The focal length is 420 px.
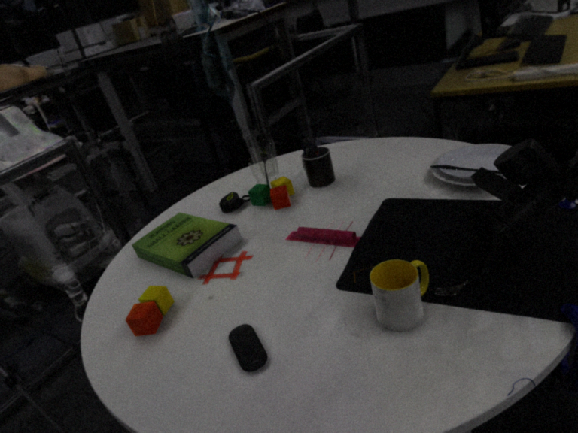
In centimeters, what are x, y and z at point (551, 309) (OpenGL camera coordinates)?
(43.1, -15.3, -68.8)

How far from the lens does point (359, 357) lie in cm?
70.3

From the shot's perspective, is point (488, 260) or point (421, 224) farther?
point (421, 224)

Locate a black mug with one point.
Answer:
[320,168]

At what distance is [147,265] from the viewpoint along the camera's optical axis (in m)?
1.138

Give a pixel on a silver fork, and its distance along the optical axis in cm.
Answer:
[448, 290], 77.5 cm

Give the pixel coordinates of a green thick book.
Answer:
(184,248)

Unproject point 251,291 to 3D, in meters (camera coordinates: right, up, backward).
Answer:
(-0.083, -0.166, -0.929)

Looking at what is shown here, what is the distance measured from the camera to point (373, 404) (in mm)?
624

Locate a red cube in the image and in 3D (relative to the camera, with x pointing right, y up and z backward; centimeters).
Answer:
[150,322], at (-28.9, -22.0, -87.1)

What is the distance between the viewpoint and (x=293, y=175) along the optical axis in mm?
1413

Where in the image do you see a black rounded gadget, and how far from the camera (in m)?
(238, 340), 0.792 m

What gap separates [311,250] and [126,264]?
1.767 feet

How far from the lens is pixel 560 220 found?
87.3 centimetres

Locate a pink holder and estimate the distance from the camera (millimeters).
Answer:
(310,233), 1031 millimeters

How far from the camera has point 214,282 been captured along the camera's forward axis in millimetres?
994

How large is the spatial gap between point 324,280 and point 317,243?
14.7 cm

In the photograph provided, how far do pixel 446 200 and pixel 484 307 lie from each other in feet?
1.245

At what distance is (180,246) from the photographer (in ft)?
3.590

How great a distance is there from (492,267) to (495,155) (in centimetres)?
52.5

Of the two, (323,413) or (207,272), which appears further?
(207,272)

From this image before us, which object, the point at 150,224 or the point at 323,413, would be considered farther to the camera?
the point at 150,224

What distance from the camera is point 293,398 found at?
667 mm
